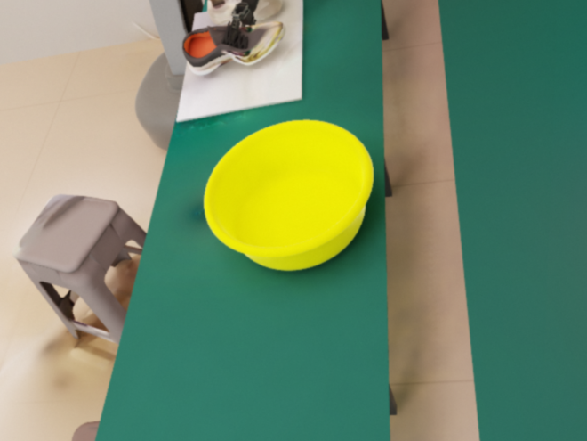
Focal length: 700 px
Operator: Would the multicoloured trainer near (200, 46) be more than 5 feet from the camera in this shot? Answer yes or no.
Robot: Yes
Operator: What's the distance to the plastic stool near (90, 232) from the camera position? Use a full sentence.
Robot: Relative to the camera, the plastic stool near (90, 232) sits at a depth of 7.2 feet.
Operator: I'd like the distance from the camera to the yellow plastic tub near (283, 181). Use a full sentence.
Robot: Seen from the camera, the yellow plastic tub near (283, 181) lies at a depth of 5.9 feet.
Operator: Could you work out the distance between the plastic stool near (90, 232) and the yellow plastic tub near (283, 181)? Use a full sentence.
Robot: The distance from the plastic stool near (90, 232) to the yellow plastic tub near (283, 181) is 2.4 feet.
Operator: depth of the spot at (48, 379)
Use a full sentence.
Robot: The camera sees the spot at (48, 379) at a depth of 8.3 feet.
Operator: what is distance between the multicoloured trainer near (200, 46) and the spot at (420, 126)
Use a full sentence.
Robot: The Euclidean distance from the multicoloured trainer near (200, 46) to the spot at (420, 126) measures 3.5 feet.
